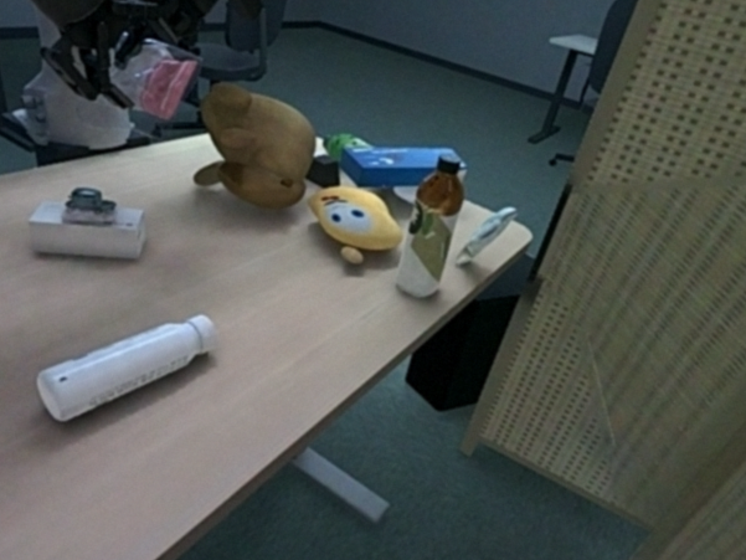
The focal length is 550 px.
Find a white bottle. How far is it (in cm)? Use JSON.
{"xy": [61, 397], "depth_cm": 48.5}
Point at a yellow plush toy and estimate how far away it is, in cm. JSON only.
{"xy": [365, 211], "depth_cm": 84.1}
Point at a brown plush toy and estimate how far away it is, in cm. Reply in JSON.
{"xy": [263, 150], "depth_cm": 85.2}
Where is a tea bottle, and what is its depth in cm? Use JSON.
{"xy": [443, 195], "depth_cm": 70.5}
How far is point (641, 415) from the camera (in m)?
1.190
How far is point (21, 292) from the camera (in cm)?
65.2
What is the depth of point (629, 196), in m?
1.045
